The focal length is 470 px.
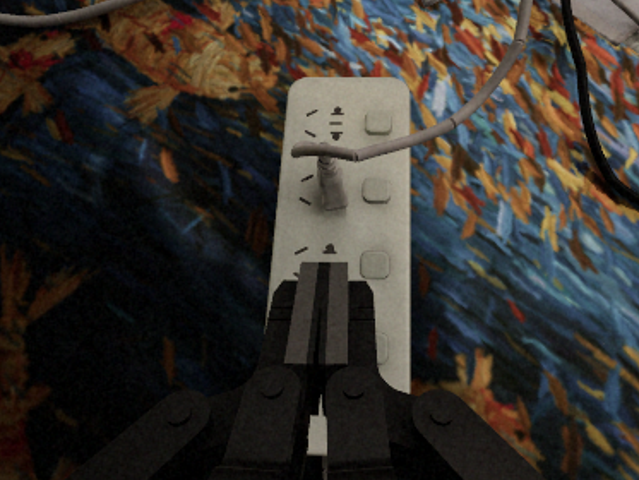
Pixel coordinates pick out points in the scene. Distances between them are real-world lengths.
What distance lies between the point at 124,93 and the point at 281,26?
117mm

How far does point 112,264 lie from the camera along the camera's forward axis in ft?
0.952

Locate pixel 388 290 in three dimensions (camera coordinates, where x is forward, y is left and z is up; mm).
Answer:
(236, -35, -26)

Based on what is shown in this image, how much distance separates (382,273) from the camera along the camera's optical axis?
23.9cm

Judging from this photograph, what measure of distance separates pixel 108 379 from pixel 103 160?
0.134 m

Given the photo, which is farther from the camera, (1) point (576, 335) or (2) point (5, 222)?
(2) point (5, 222)

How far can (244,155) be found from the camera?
305mm

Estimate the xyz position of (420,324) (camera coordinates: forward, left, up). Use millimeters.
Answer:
(253, -55, -46)

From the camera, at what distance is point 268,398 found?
0.100 meters

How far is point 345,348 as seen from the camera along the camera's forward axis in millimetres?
110

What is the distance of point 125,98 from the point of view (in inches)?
12.97

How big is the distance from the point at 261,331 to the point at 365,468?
185 millimetres

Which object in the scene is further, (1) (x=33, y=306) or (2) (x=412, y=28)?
(2) (x=412, y=28)

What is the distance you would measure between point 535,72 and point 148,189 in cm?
25.8

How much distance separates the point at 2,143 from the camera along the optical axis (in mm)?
328

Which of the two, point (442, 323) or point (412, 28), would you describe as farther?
point (412, 28)

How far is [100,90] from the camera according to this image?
1.092 feet
